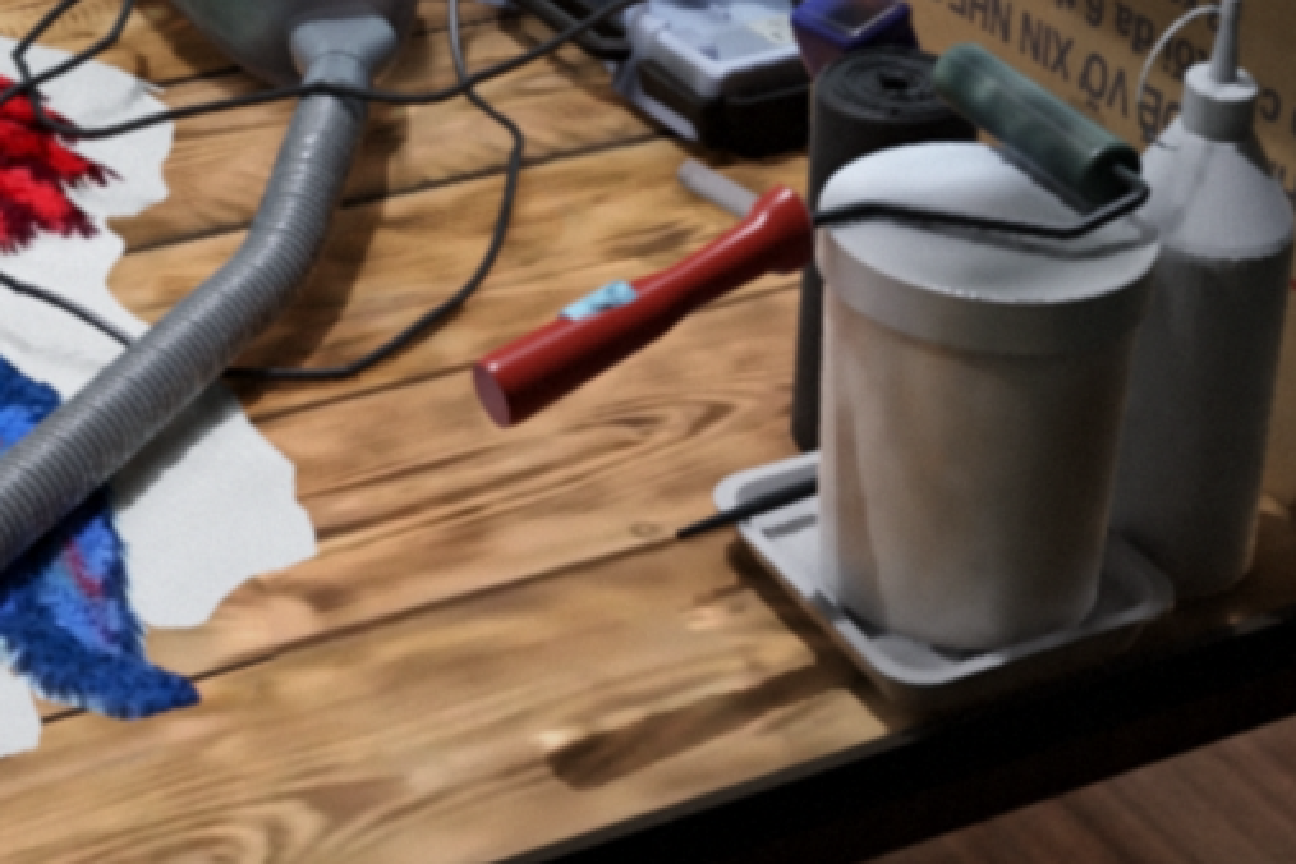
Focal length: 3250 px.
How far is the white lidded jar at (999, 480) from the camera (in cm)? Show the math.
Real size ≈ 10.9 cm
Edges: (821, 457), (1111, 495)
Size in the image = √((1111 - 821)² + (495 - 457)²) = 292 px
Depth = focal length × real size / size in the image = 3250 × 10.9 / 292 = 121.3 cm
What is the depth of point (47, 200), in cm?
151.2
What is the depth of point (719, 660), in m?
1.230
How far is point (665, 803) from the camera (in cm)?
115.6
